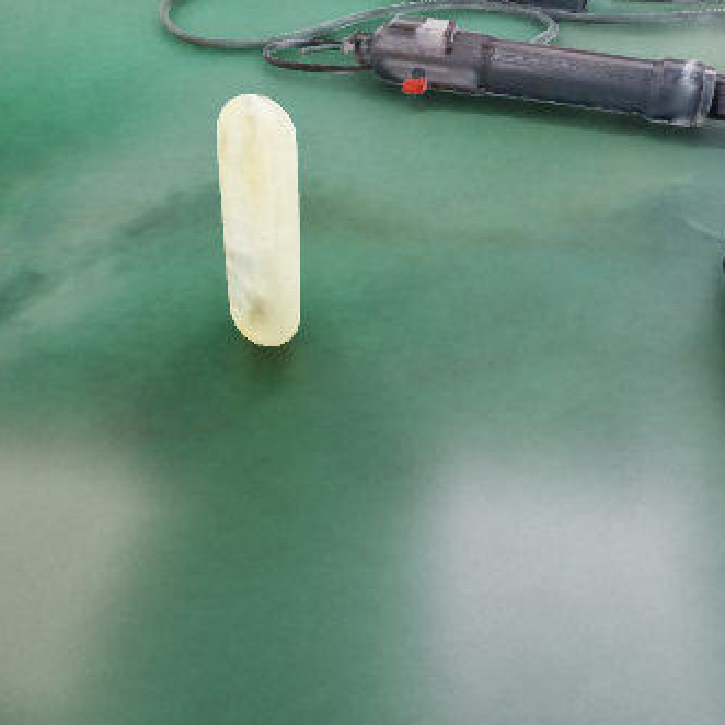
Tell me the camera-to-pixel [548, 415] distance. Approx. 0.296 metres.
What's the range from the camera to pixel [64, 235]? Approx. 0.366 metres.
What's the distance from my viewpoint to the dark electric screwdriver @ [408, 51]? Approx. 0.478 metres.
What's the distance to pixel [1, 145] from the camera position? Approx. 0.425 metres.
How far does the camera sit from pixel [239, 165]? Approx. 0.254 metres.
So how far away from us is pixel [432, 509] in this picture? Approx. 0.264 metres.
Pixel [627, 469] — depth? Approx. 0.279 metres.
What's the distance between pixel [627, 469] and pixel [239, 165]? Approx. 0.157 metres.
